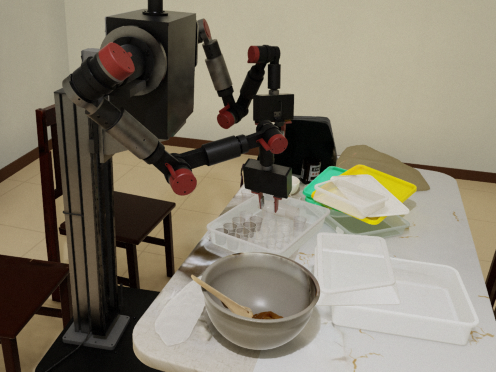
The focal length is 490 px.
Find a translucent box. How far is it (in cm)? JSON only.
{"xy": [356, 196], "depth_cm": 158.2}
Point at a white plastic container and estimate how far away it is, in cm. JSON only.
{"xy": [350, 258], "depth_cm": 131.1}
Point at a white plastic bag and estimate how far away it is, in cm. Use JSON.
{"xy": [186, 302], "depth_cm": 117.2}
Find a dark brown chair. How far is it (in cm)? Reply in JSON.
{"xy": [137, 216], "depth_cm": 235.5}
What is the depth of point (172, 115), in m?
1.334
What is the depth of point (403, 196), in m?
1.664
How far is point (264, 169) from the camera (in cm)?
145.1
